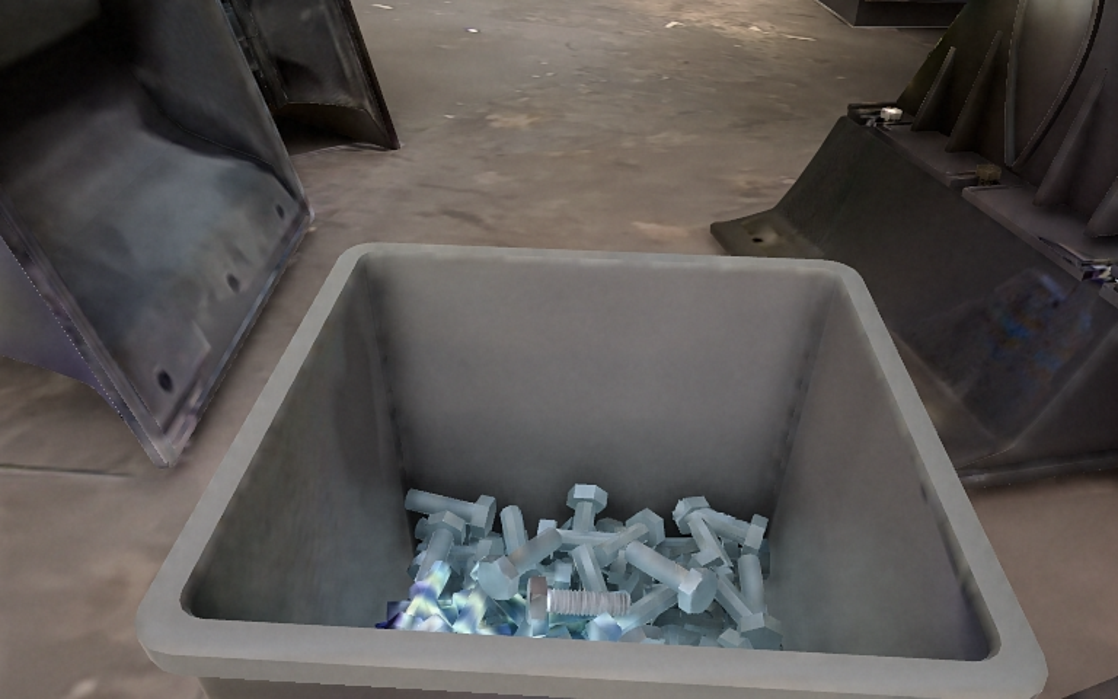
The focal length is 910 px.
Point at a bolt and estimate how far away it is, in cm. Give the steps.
Pixel: (660, 567)
Edges: (629, 563), (714, 597)
Size in pixels = √((714 - 629)² + (597 - 563)²) = 92 px
True size ≈ 2.3 cm
Depth = focal length × true size / size in pixels = 910 × 2.3 / 92 = 22.8 cm
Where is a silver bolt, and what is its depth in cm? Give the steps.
Pixel: (575, 602)
Edges: (525, 599), (630, 599)
Size in pixels = 630 - 525 = 105 px
True size ≈ 2.4 cm
Depth = focal length × true size / size in pixels = 910 × 2.4 / 105 = 20.8 cm
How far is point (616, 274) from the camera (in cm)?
22.5
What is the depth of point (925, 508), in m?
0.155
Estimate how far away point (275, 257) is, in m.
0.484
